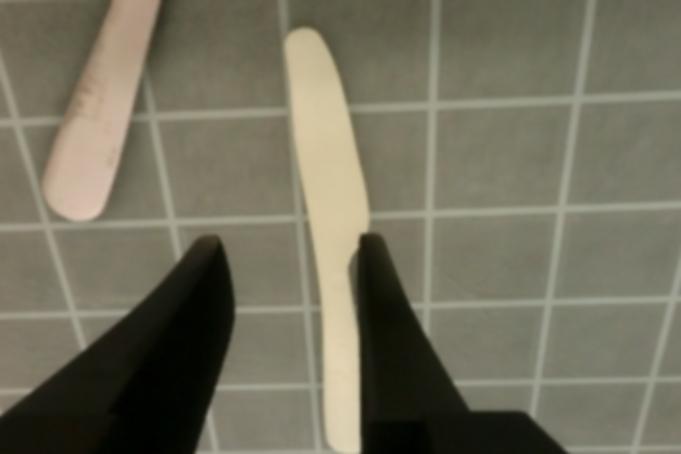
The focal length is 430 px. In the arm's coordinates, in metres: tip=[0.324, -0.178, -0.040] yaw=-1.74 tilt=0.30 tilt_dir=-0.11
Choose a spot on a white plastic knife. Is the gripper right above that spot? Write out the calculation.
White plastic knife: at (347, 208)
Where the gripper would land: (319, 187)
Error right in the picture ~ 0.009 m
Error up in the picture ~ -0.008 m
Picture right, in the arm's axes = (cos(yaw), sin(yaw)) = (cos(-1.74), sin(-1.74)) = (-0.168, -0.986)
Picture up, in the arm's axes = (-sin(yaw), cos(yaw)) = (0.986, -0.168)
Move = error right * picture right + error up * picture up = 0.009 * (-0.168, -0.986) + (-0.008) * (0.986, -0.168) = (-0.009, -0.008) m
Target = tip + move = (0.324, -0.178) + (-0.009, -0.008) = (0.315, -0.186) m
Distance to move = sqrt((-0.009)**2 + (-0.008)**2) = 0.012 m
Lined up (within 0.02 m)? 0.012 < 0.02, so yes
